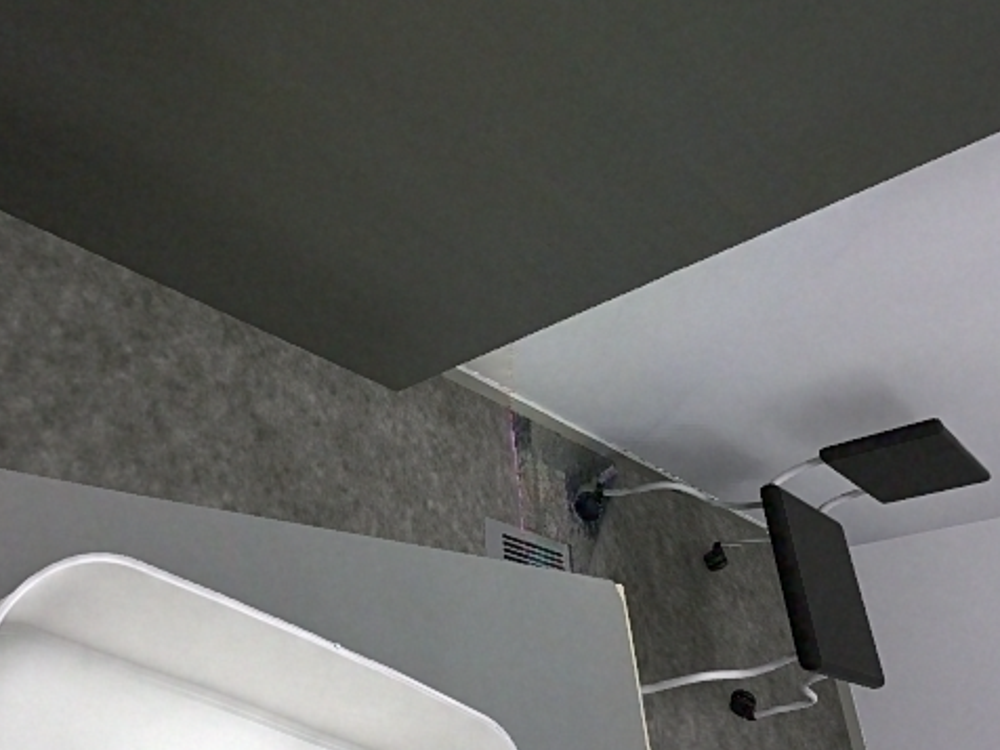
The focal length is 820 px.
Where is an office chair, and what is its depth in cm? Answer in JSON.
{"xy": [807, 597], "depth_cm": 184.2}
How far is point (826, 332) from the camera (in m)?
1.80
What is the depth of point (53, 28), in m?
0.97
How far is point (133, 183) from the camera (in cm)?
120.0
